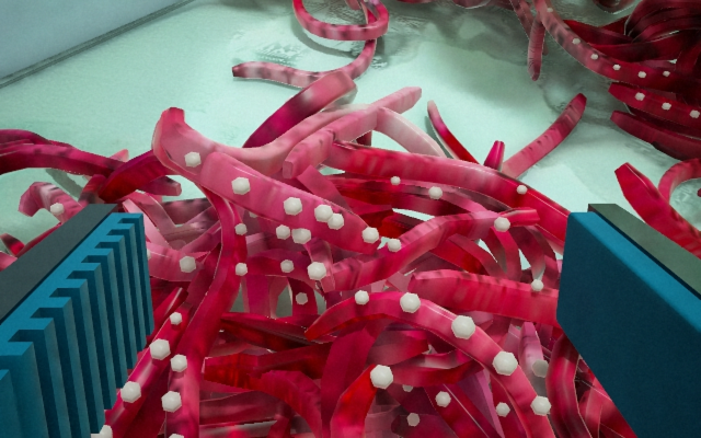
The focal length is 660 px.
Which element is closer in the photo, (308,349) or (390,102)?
(308,349)

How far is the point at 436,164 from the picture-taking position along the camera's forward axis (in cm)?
23.4

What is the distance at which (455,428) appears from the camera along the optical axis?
0.18m

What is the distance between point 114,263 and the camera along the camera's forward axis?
7.1cm

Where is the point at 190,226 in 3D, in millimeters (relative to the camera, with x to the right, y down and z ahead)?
(-58, 3, 237)

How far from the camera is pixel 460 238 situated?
207mm

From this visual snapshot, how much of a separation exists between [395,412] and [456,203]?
2.81 inches

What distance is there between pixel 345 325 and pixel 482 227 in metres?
0.07

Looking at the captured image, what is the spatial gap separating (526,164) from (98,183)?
19.1cm

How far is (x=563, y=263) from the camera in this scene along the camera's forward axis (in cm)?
8.6

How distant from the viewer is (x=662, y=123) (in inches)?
13.20

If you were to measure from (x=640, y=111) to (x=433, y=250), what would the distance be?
19.1 cm

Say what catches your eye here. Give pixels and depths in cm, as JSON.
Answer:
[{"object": "curved red strip", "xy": [50, 157], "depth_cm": 25.1}]

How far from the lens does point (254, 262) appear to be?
21.2 centimetres

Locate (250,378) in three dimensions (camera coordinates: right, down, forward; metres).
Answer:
(-0.026, 0.041, 0.171)

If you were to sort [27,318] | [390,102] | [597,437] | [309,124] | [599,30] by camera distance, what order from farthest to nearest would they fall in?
[599,30], [390,102], [309,124], [597,437], [27,318]

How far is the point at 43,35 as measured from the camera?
0.37 metres

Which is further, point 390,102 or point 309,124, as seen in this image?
point 390,102
